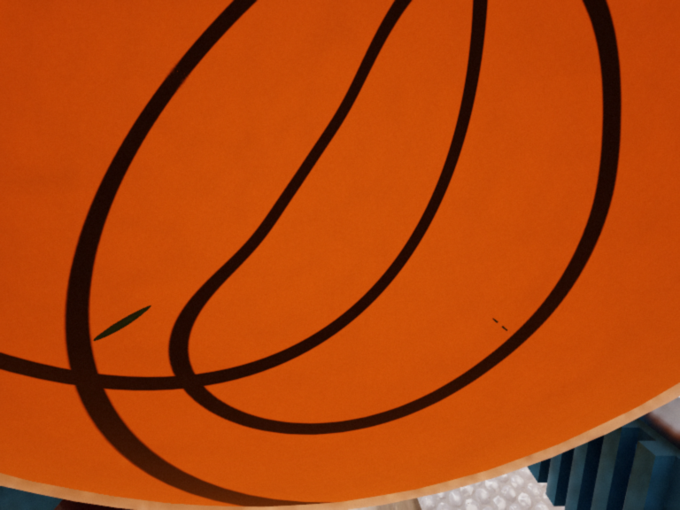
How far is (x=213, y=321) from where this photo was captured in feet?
0.26

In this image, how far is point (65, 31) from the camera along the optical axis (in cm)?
7.2

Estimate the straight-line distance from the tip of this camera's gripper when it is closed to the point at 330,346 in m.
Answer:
0.004

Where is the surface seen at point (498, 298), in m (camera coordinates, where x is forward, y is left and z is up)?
(0.072, -0.035, -0.010)

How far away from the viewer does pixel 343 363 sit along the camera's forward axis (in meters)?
0.07

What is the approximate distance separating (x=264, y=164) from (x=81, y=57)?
0.05 metres

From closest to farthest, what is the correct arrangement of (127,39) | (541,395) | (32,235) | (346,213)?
(541,395) → (32,235) → (127,39) → (346,213)

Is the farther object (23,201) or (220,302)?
(220,302)

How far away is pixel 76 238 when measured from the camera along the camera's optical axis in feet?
0.23

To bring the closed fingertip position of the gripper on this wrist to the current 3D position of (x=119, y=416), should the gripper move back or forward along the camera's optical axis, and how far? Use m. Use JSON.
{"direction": "back", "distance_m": 0.036}

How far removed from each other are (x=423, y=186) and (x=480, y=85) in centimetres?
3.2

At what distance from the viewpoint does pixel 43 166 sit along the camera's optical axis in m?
0.07

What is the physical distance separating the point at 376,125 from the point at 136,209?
7.9 cm

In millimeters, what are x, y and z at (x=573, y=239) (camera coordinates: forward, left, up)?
(65, -47, 3)

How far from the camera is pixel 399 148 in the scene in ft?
0.36

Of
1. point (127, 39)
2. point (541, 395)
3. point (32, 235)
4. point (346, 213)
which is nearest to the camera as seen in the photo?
point (541, 395)

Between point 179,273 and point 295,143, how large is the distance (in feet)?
0.20

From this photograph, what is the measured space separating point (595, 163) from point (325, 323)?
0.07 m

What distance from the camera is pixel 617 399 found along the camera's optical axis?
0.090ft

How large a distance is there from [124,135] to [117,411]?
0.240 ft

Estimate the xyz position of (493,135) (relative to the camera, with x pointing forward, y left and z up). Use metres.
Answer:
(0.092, -0.043, 0.034)

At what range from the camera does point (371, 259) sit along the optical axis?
4.08 inches

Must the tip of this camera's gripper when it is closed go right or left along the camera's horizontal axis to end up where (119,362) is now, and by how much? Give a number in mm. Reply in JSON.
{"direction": "left", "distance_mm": 33}

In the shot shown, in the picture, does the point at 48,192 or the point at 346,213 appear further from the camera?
the point at 346,213

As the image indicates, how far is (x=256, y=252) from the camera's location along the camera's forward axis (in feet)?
0.34

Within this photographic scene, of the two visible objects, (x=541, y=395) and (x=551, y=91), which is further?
(x=551, y=91)

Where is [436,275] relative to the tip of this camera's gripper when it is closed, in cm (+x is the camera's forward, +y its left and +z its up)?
(1.1, -3.2, 1.5)
